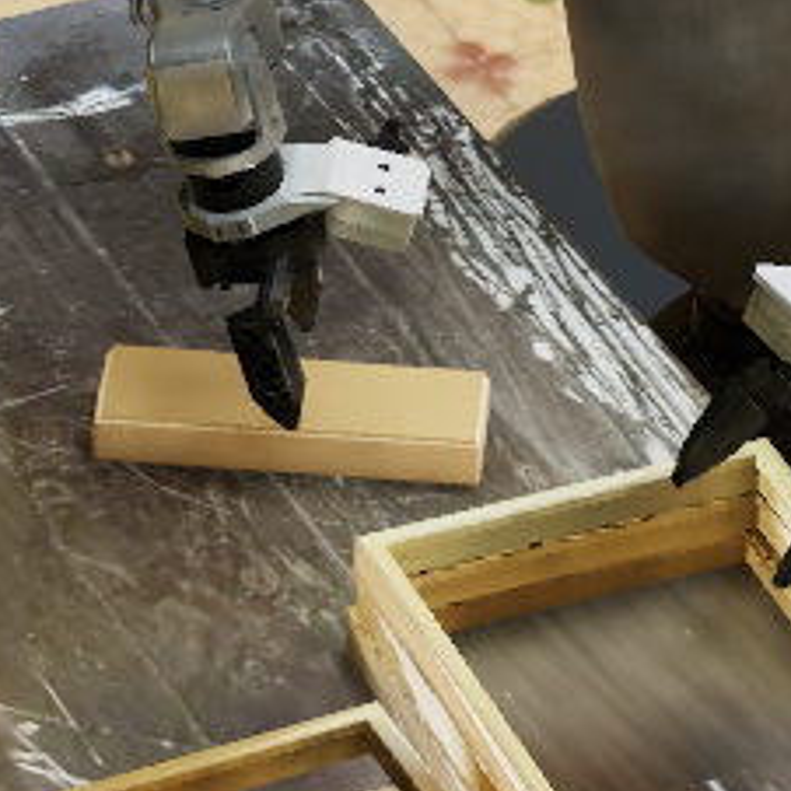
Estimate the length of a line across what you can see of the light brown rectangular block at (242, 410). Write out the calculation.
True size: about 19.6 cm
Edge pixels: (98, 401), (485, 427)
Apparent size = sqrt((485 - 98)^2 + (427 - 401)^2) = 388 px
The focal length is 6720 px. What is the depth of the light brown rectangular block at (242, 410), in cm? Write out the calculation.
Distance = focal length * true size / apparent size = 6720 * 19.6 / 388 = 339.5 cm
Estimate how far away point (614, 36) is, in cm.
348.4
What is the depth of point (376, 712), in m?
3.116
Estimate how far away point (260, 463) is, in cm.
338.7
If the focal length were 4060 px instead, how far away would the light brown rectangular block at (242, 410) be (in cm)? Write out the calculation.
Distance = focal length * true size / apparent size = 4060 * 19.6 / 388 = 205.1 cm
